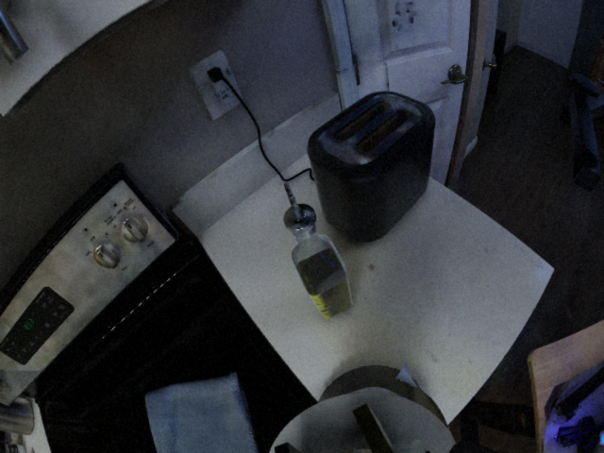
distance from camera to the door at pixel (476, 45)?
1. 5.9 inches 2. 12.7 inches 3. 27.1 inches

3

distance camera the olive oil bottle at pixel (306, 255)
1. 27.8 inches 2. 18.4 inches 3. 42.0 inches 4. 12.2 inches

4

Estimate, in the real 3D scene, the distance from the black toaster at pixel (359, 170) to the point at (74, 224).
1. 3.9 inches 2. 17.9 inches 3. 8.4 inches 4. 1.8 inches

2

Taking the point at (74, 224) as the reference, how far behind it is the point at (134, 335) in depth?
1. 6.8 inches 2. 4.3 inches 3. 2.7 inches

1

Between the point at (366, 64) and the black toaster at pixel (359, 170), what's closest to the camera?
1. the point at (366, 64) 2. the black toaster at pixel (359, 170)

2

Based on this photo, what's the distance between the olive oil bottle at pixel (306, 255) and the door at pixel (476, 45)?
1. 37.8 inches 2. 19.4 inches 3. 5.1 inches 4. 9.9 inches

1

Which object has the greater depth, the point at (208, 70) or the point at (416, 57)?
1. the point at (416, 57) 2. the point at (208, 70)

1

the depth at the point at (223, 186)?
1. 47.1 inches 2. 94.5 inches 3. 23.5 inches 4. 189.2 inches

3

